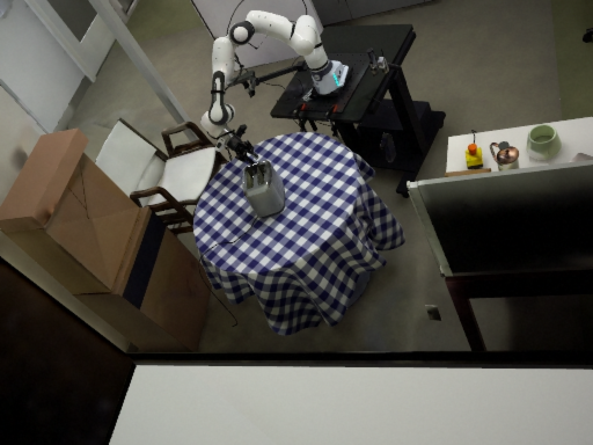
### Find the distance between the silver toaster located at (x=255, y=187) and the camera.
Estimated at 2.94m.

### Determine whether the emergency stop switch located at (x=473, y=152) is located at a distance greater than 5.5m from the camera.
no

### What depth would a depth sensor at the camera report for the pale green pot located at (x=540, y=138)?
Roughly 2.70m from the viewpoint.

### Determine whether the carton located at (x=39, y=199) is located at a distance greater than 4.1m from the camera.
no

